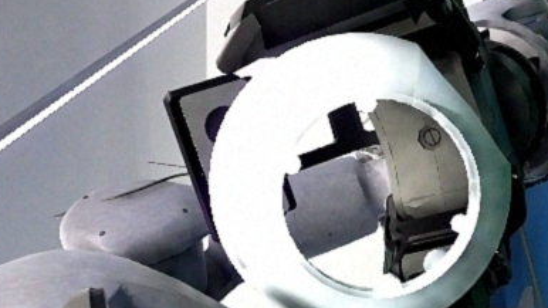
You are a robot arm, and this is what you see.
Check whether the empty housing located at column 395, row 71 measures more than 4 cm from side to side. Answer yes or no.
Yes
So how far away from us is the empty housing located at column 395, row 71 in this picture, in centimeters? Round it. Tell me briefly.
About 14 cm.
